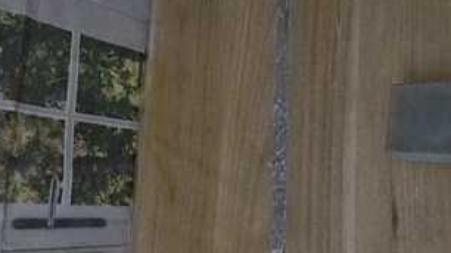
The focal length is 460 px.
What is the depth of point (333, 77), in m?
0.457
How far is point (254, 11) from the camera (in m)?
0.549
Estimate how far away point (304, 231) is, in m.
0.453
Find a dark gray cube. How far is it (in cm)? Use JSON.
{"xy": [448, 109], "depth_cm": 32.3}
